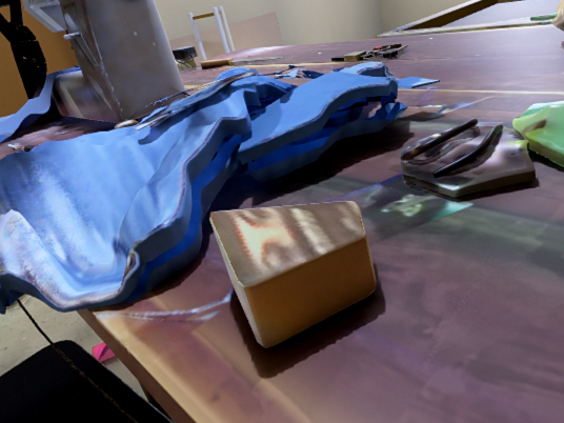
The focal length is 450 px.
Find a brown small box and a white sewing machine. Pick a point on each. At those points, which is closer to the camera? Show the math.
Brown small box: pixel (313, 250), depth ≈ 20.6 cm
White sewing machine: pixel (114, 7), depth ≈ 65.7 cm
Compare the depths: 20.6 < 65.7
Closer to the camera: brown small box
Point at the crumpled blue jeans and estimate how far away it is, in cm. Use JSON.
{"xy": [106, 207], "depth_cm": 32.6}
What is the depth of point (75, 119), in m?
0.86
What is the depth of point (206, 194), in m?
0.33
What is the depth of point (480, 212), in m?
0.28
